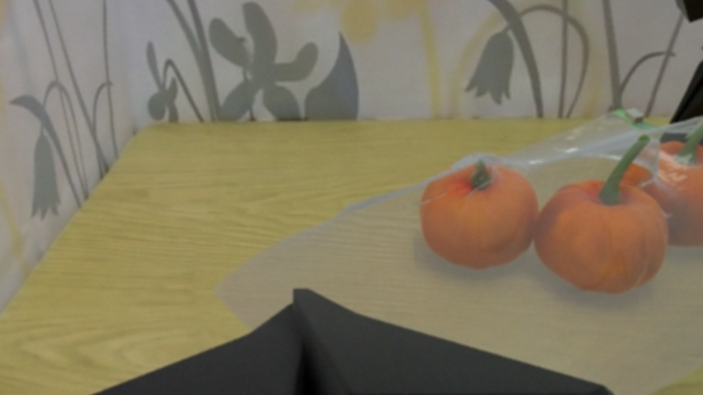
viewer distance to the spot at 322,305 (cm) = 10
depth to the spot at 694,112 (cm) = 60
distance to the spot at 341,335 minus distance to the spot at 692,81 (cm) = -54
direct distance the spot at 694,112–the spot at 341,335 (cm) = 59
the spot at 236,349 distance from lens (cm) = 8
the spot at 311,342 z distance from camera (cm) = 8
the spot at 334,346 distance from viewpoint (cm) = 7
